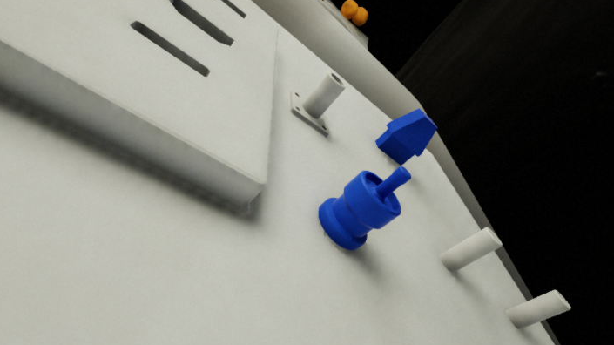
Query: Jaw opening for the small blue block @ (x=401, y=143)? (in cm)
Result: 2.6
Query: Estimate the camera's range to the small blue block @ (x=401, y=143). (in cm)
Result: 15.0
